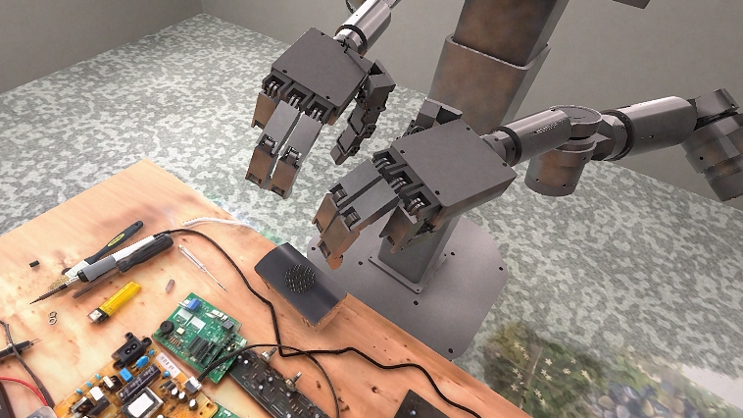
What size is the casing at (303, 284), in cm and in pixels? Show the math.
Physical size ≈ 13.6 cm
Endpoints: (269, 252), (332, 312)
Size in pixels = √((332 − 269)² + (312 − 252)²) = 87 px
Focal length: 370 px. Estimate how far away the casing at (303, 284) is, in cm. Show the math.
Depth = focal length × physical size / size in pixels = 370 × 13.6 / 87 = 57.8 cm
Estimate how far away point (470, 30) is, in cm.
56.7
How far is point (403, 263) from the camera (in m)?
0.991
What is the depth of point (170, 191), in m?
0.726
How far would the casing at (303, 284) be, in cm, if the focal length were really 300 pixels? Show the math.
Depth = focal length × physical size / size in pixels = 300 × 13.6 / 87 = 46.9 cm
